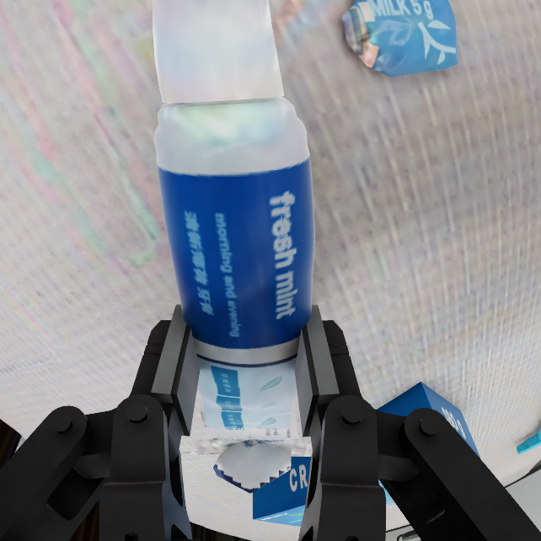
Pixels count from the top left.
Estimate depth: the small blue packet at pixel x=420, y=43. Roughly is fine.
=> 10 centimetres
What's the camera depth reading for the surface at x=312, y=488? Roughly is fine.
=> 7 centimetres
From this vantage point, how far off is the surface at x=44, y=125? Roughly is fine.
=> 11 centimetres
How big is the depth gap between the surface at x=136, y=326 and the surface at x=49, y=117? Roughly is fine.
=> 7 centimetres
